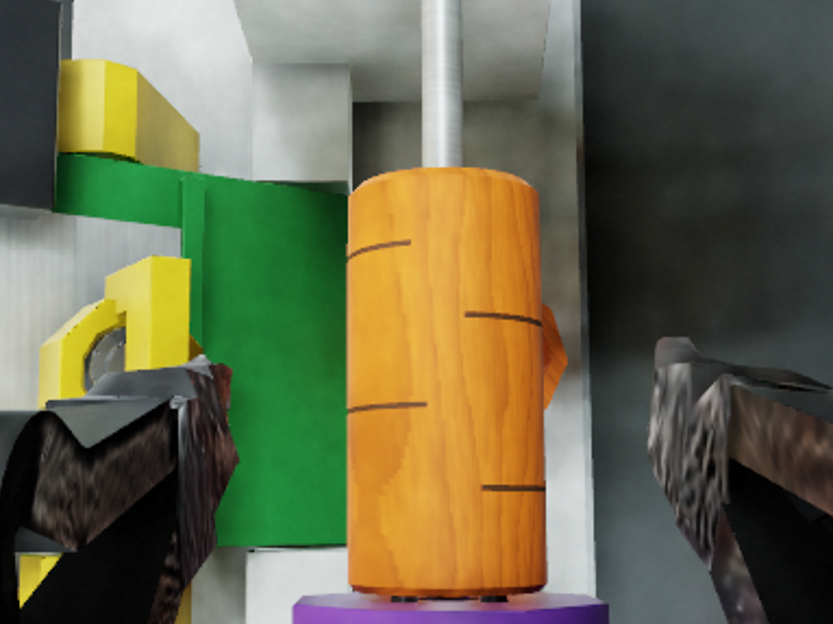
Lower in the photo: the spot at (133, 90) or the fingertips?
The fingertips
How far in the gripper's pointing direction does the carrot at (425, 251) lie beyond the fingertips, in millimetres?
7mm
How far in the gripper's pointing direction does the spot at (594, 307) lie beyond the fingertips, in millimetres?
124mm
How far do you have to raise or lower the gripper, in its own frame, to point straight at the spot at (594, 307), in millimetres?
20mm down
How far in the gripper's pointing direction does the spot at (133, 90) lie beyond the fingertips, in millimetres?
85mm
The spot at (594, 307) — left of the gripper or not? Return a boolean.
False
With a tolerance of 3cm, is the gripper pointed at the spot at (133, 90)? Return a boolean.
False
